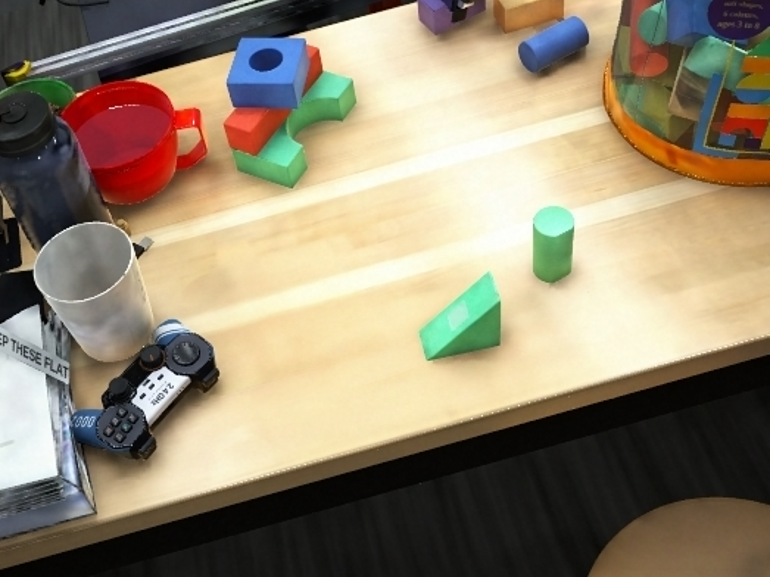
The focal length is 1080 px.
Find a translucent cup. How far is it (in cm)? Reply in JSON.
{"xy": [106, 299], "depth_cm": 101.2}
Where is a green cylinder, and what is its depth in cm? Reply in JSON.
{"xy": [552, 220], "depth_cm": 103.4}
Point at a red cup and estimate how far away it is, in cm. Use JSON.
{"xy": [142, 155], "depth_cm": 121.9}
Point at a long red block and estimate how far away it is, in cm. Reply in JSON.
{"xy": [258, 130], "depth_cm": 119.0}
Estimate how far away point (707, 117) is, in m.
1.063
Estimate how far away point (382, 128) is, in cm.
125.5
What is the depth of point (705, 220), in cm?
109.8
